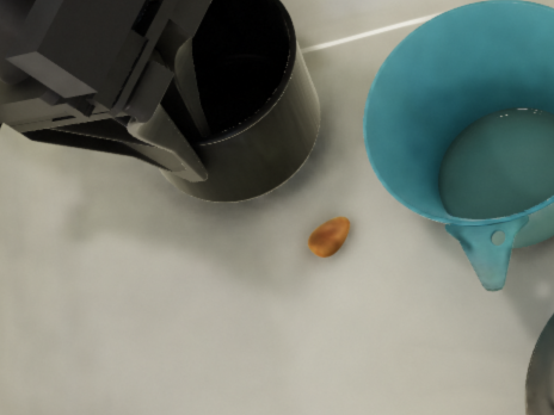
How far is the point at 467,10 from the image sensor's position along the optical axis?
1.03 m

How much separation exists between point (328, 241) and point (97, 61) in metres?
0.22

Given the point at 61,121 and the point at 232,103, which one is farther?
the point at 232,103

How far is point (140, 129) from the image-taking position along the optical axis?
95.5 centimetres

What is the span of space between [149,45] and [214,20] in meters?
0.15

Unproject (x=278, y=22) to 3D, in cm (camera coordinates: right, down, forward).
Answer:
(0.1, -7.4, 105.2)

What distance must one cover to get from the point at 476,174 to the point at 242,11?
0.11 meters

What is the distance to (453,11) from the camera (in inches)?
40.45

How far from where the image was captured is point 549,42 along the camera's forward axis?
3.364 ft

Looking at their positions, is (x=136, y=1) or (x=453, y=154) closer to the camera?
(x=136, y=1)

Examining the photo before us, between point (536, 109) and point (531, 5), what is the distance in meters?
0.06

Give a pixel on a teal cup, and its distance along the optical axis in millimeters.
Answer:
(525, 76), 1047 millimeters

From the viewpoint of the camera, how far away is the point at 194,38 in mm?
1083

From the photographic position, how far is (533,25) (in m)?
1.02

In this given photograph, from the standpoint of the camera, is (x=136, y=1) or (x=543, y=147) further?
(x=543, y=147)

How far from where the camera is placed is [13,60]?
0.87m

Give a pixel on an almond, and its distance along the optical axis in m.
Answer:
(324, 247), 1.060 m

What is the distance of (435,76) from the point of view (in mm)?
1041

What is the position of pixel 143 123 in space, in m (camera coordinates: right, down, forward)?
(-0.046, -0.029, 0.926)
